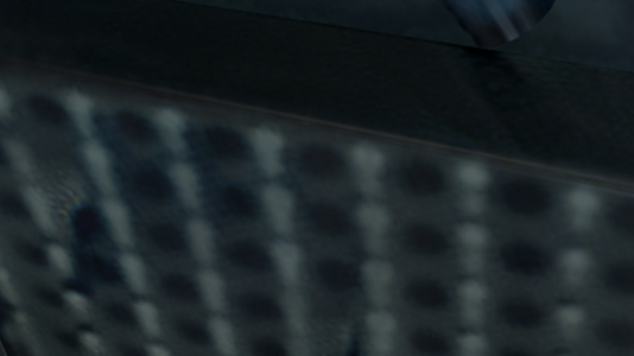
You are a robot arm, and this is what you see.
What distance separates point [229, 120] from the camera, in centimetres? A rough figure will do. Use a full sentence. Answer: The range from the camera to point [229, 120] is 11 centimetres.
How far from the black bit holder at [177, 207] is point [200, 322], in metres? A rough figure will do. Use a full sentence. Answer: The real-world distance between point [200, 322] and the black bit holder at [177, 207] is approximately 0.02 metres.
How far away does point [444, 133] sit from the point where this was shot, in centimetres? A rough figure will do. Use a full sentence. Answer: In this image, the depth of point [444, 133] is roughly 10 centimetres.
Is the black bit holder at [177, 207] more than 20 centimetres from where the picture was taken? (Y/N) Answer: N.
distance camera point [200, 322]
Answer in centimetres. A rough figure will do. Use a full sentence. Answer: In camera coordinates, point [200, 322] has a depth of 13 centimetres.
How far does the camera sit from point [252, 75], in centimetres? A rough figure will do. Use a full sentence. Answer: The distance from the camera to point [252, 75] is 11 centimetres.
